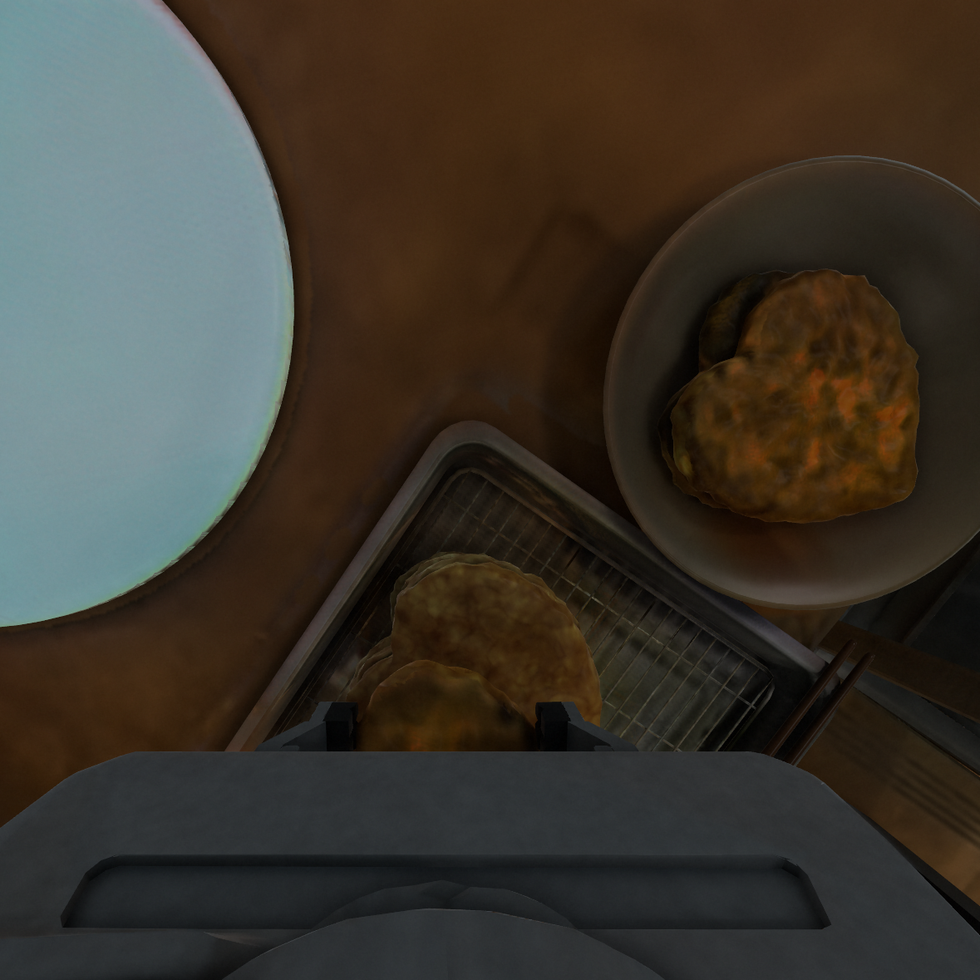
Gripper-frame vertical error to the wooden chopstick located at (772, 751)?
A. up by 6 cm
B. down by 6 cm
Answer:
B
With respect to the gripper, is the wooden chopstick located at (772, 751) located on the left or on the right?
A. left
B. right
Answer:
B
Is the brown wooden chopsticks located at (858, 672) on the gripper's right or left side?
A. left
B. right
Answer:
B
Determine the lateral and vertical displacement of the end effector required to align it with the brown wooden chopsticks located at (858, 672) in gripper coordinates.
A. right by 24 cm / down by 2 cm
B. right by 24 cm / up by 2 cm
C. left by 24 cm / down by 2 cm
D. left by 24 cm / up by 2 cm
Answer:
A
